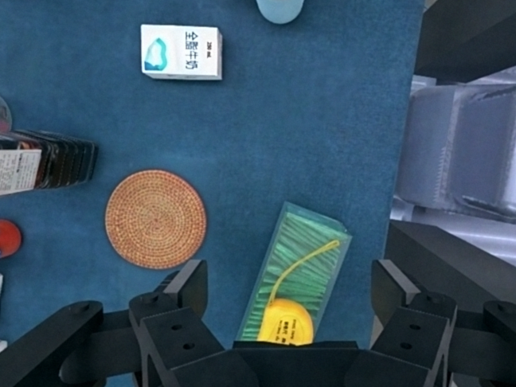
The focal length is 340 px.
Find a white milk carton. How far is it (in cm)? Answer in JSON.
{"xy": [164, 61], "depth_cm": 47.4}
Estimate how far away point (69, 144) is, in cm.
45.3
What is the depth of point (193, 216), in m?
0.533
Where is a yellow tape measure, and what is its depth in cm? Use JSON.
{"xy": [275, 327], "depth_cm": 41.9}
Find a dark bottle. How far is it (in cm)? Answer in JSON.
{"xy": [58, 159], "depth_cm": 43.6}
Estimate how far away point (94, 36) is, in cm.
51.2
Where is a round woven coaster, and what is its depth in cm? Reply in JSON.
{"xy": [154, 205], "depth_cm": 53.2}
